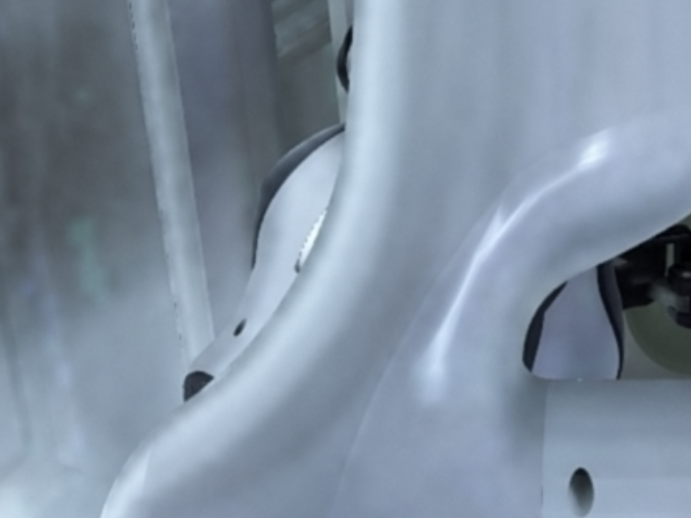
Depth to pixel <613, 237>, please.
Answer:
0.66 metres.
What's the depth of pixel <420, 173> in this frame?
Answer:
0.64 metres.
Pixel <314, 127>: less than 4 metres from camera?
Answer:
Yes.
